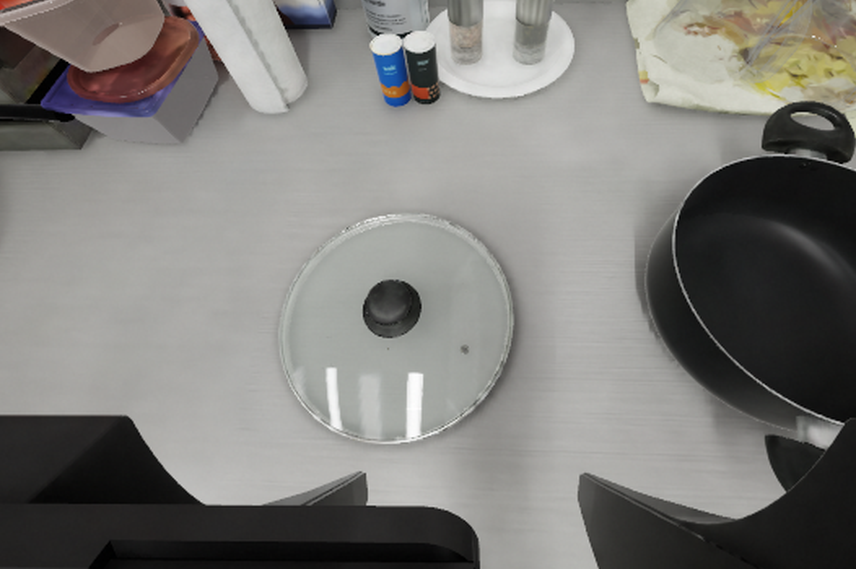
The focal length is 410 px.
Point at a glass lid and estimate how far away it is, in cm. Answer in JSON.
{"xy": [362, 358], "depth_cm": 39.6}
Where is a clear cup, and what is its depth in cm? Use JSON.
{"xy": [738, 2], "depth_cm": 48.8}
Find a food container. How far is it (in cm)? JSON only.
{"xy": [202, 67], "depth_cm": 58.3}
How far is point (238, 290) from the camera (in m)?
0.468
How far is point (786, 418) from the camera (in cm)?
32.1
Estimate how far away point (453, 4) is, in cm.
54.2
